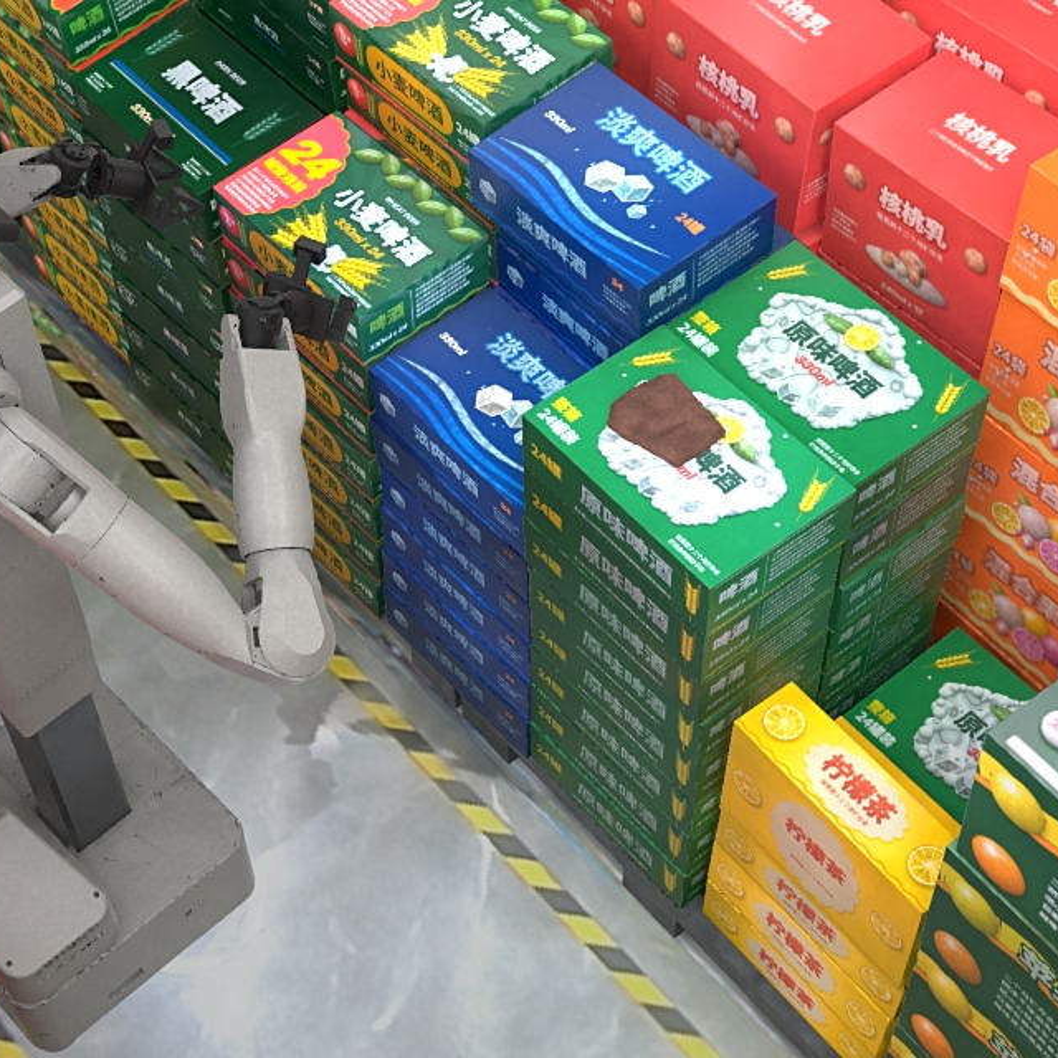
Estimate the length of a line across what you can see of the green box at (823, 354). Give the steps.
Physical size ~ 41.9 cm
Edge pixels: (749, 269), (931, 476)
Size in pixels = sqrt((931 - 749)**2 + (476 - 269)**2) = 276 px
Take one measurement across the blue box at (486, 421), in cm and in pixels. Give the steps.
Physical size ~ 29.2 cm
Edge pixels: (436, 474), (560, 347)
Size in pixels = sqrt((560 - 436)**2 + (474 - 347)**2) = 177 px
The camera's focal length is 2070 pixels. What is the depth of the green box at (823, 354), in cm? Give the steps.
Distance = focal length * physical size / size in pixels = 2070 * 41.9 / 276 = 314.2 cm
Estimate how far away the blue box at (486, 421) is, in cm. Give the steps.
Distance = focal length * physical size / size in pixels = 2070 * 29.2 / 177 = 341.5 cm
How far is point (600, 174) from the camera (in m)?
3.158
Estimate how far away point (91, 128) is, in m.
3.799
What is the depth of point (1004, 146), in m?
3.075
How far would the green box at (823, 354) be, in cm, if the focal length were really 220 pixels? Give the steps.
Distance = focal length * physical size / size in pixels = 220 * 41.9 / 276 = 33.4 cm
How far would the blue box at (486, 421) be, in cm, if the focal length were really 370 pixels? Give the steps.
Distance = focal length * physical size / size in pixels = 370 * 29.2 / 177 = 61.0 cm
